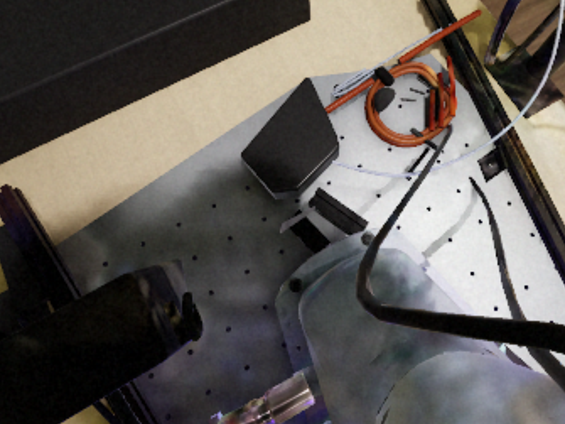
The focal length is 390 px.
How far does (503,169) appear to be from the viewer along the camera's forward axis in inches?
15.26

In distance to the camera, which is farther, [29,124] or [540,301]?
[29,124]

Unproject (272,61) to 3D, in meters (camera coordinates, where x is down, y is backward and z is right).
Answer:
(-0.189, -0.477, -0.009)

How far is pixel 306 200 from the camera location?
1.386 ft

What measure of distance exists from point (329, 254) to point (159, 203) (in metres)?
0.194

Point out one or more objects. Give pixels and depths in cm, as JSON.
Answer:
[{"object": "power brick", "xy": [302, 120], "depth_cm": 40.8}, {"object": "coiled cord", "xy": [376, 124], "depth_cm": 41.6}]

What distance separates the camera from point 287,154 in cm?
40.2

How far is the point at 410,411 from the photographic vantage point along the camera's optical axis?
0.171 meters

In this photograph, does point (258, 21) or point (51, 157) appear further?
point (51, 157)

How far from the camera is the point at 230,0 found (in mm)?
400

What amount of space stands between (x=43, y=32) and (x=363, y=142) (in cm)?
34.3

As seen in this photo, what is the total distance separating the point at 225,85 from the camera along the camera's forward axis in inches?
18.77

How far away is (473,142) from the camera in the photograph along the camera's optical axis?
41.2 cm

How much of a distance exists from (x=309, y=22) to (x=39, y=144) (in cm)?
34.6

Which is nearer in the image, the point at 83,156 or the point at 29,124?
the point at 29,124

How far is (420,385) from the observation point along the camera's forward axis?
0.186 m

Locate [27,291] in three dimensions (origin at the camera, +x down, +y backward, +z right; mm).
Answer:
(74, -437, -244)

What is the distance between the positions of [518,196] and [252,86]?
0.334 meters
